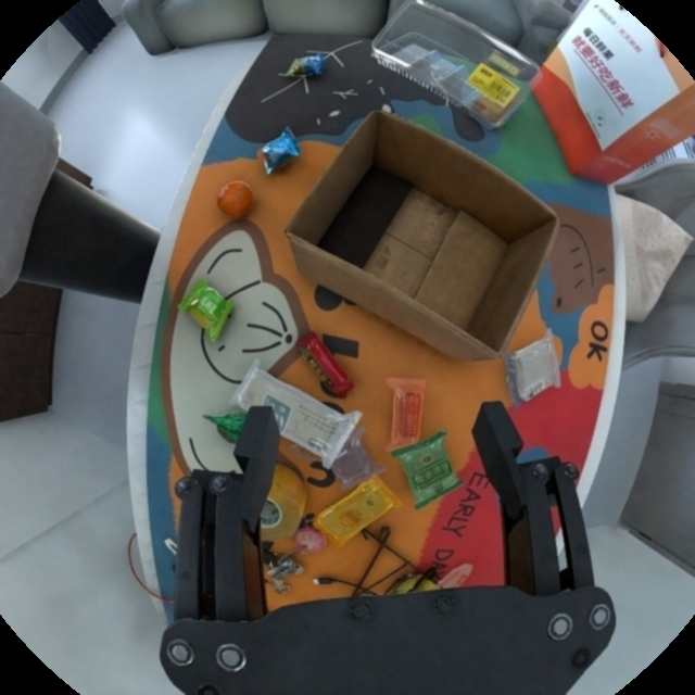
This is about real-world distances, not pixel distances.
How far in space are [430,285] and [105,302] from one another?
1.38 metres

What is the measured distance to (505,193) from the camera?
22.5 centimetres

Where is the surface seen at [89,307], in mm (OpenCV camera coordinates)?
(-1193, -183, 1032)

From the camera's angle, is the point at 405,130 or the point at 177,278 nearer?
the point at 405,130

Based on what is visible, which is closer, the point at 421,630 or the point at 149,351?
the point at 421,630

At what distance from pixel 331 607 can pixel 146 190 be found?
5.049ft

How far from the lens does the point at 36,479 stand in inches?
22.15

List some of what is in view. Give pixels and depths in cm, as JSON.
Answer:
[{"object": "green snack packet", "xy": [437, 475], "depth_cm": 29.1}, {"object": "brown cardboard box", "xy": [440, 214], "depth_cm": 30.3}, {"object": "orange tangerine", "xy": [241, 196], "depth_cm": 28.2}, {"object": "yellow rice cracker pack", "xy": [351, 514], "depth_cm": 28.7}, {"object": "pink keychain charm", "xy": [310, 540], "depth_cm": 30.8}, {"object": "clear plastic food container", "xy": [418, 37], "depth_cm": 23.7}]

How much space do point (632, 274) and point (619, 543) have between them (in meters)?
1.42

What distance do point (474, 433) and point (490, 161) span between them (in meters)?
0.37

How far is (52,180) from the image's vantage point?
6.28 inches

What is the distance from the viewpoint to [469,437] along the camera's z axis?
0.31 m

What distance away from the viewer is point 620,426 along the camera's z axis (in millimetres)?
1038

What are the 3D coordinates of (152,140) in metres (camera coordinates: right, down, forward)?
(-0.960, -1.019, 1.021)

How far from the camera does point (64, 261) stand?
21.2 centimetres

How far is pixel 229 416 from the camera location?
11.01 inches

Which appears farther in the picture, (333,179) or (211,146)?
(211,146)

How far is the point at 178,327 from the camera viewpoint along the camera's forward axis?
0.31m
